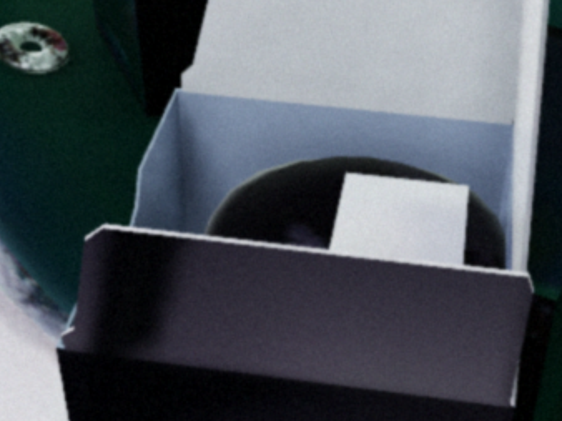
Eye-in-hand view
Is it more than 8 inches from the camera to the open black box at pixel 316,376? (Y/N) N
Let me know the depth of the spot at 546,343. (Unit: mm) Somewhere near 247 millimeters.
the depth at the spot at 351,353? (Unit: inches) Looks like 6.0 inches.
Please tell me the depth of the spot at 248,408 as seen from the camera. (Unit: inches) Approximately 6.5 inches.
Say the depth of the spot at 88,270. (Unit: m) I'd say 0.145 meters.
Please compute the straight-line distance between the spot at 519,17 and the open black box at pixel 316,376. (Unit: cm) Just about 7.8 centimeters.
